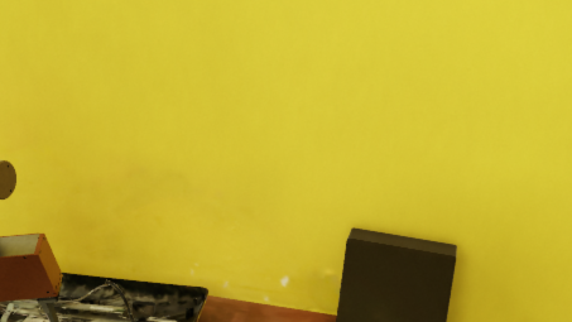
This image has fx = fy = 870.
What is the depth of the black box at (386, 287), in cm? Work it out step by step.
Real span ~ 18.2 cm
Edge pixels: (341, 280), (449, 298)
Apparent span = sqrt((449 - 341)**2 + (298 - 280)**2) = 109 px
Depth = focal length * real span / apparent span = 870 * 18.2 / 109 = 145.3 cm
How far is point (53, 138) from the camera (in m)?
1.509
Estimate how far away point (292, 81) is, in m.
1.427
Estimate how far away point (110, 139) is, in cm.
149.8
